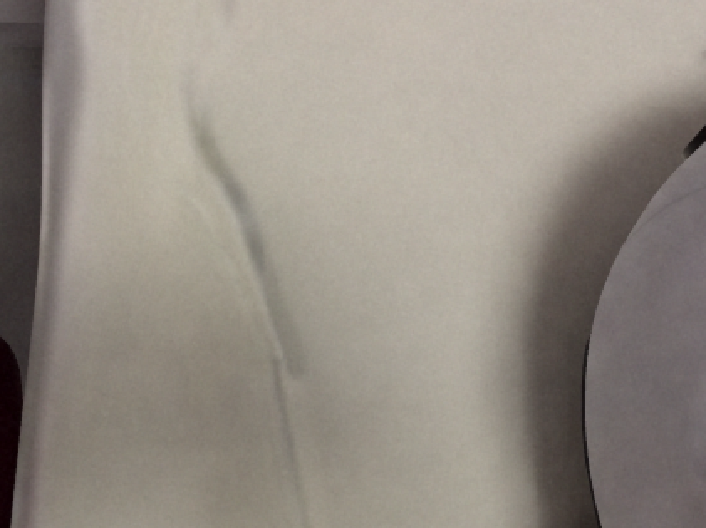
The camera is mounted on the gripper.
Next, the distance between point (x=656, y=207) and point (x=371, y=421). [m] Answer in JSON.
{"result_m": 0.103}
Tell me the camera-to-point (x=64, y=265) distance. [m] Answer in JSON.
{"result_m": 0.392}
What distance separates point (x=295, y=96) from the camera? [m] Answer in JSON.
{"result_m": 0.419}
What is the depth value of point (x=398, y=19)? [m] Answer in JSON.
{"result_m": 0.432}
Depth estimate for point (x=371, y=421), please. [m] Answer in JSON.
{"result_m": 0.378}
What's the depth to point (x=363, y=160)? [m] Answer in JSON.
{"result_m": 0.411}
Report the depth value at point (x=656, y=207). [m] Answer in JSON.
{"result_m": 0.347}
